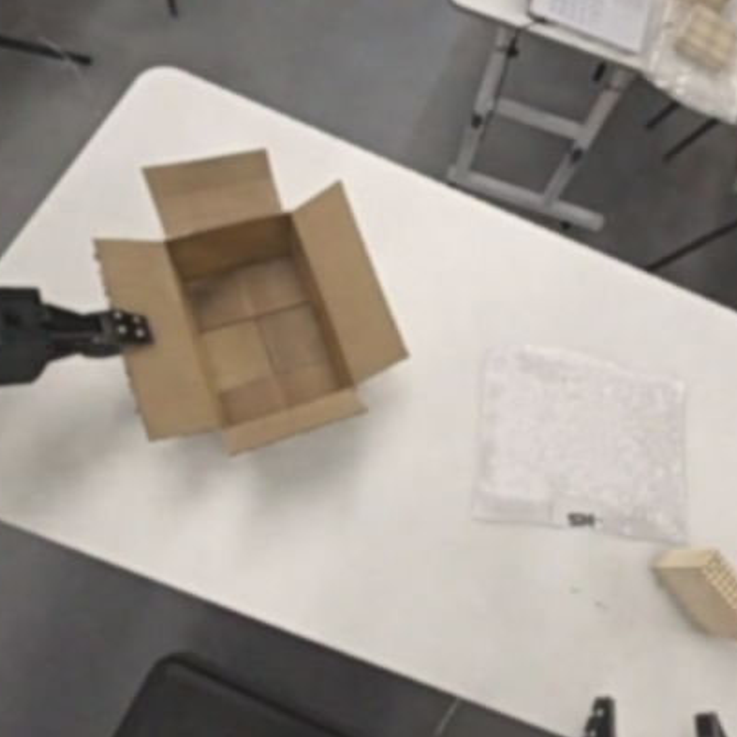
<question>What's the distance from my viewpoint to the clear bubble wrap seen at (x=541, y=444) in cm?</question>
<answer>Approximately 72.4 cm.</answer>
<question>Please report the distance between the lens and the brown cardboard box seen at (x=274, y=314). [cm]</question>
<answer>Approximately 75.3 cm.</answer>
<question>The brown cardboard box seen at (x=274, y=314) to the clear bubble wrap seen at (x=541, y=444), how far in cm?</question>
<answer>Approximately 36.4 cm.</answer>
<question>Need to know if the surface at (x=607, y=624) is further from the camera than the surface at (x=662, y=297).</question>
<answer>No.</answer>
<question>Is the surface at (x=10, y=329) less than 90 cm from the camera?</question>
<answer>Yes.</answer>
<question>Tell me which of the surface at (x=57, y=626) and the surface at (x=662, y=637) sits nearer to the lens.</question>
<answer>The surface at (x=662, y=637).</answer>
